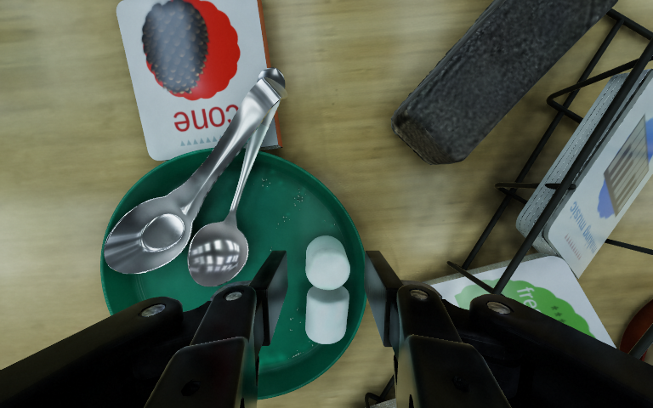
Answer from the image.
From the lens, the silver utensil @ 136,237 is about 0.145 m away.
The distance between the lens and the spot at 164,405 is 0.027 m.
The range from the camera to the round steel spoon @ 212,246 is 0.152 m.
Of the two, the spot at 324,23 and the black wire basket @ 644,58, the one nearest the camera is the black wire basket @ 644,58.
The depth at the spot at 343,322 is 0.139 m.
